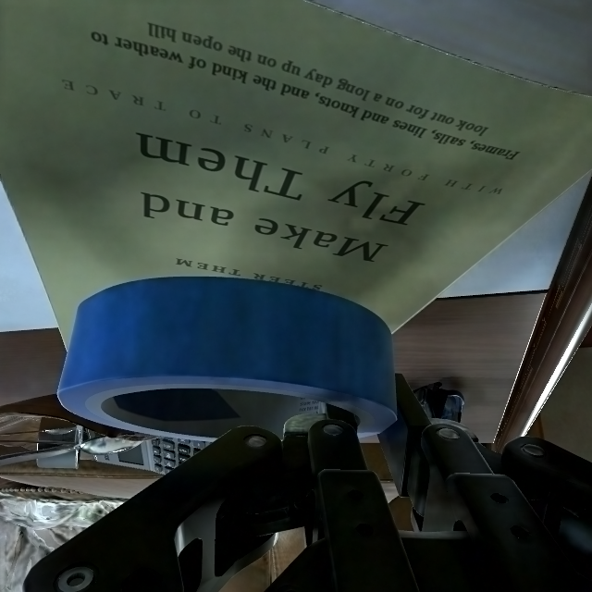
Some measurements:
**Depth estimate for the metal measuring spoons at [92, 446], please.**
16.0 in

**How far away does the blue tape roll at [234, 356] sit from the point where this was shot?**
4.3 in

**Of point [247, 152] and point [491, 277], which one is farther from the camera?**
Point [491, 277]

